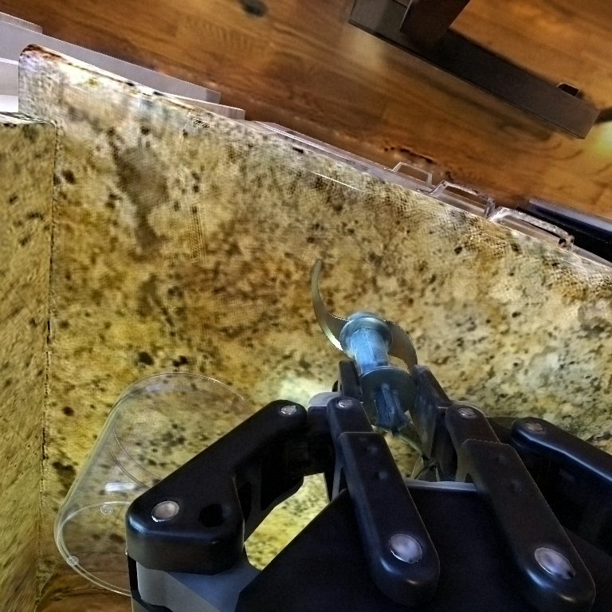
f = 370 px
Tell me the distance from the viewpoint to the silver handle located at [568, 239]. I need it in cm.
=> It's 33.7 cm away.
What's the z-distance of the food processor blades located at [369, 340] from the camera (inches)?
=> Roughly 7.2 in.
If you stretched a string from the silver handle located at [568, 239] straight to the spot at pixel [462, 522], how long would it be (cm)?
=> Around 34.7 cm, point to point.
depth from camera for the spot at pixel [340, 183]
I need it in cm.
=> About 22.8 cm from the camera.
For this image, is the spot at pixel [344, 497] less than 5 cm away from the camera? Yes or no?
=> no
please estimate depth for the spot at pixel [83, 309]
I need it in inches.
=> It's roughly 10.9 in from the lens.
